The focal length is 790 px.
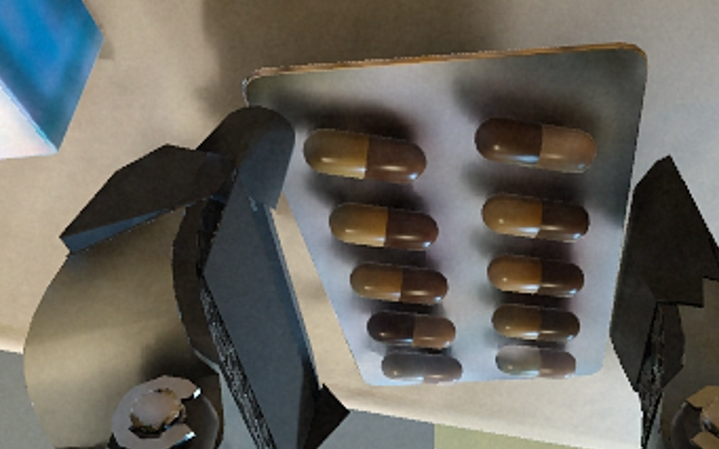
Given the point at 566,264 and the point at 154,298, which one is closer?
the point at 154,298

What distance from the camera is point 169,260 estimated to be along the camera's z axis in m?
0.09

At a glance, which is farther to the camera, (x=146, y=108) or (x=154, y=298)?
(x=146, y=108)

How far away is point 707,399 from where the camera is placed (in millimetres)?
80

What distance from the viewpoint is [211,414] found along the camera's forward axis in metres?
0.08

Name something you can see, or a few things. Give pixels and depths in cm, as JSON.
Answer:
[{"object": "small blister pack", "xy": [448, 283], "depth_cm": 14.7}]

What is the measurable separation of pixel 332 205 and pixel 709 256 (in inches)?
2.33

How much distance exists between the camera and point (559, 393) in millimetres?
249

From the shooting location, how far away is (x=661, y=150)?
0.15 metres

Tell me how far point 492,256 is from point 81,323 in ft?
0.24

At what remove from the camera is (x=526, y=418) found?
10.49 inches

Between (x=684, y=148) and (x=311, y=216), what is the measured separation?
0.256 feet

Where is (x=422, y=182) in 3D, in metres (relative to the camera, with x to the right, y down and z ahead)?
(0.010, -0.007, 0.124)

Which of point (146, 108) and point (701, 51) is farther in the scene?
point (146, 108)

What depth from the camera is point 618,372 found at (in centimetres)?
23.5

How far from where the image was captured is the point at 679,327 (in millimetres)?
97

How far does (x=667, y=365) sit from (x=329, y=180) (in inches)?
2.31

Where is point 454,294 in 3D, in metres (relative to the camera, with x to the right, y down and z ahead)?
(0.018, 0.013, 0.149)
